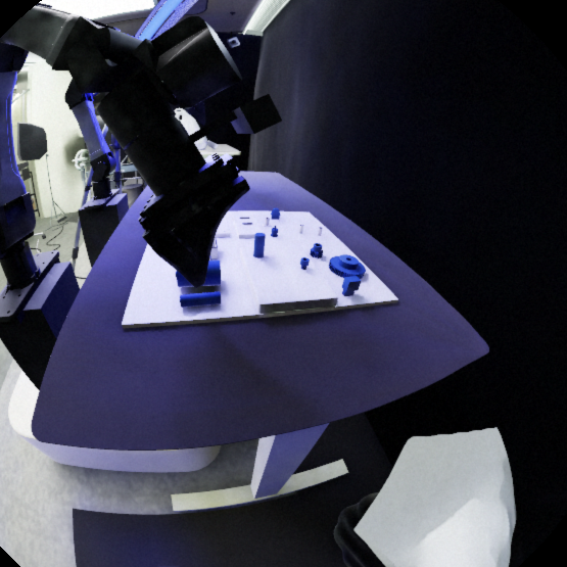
Query: Check if the point at (x=134, y=196) is closer to camera than the thin blue rod at (x=193, y=299).
Result: No.
Query: Check if the white bag at (x=424, y=505) is closer to camera than the point at (x=167, y=390).
Result: No.
Query: Check if the point at (x=30, y=283) is closer to camera than the point at (x=141, y=229).
Result: Yes.
Query: Check if the point at (x=462, y=506) is closer to camera than the point at (x=81, y=443).
Result: No.
Query: Compute the depth of the point at (x=309, y=245) in camera coordinates.
Result: 0.481 metres.
Query: Distance between the point at (x=141, y=229) and the white bag at (x=424, y=505) please
Result: 0.750 metres.
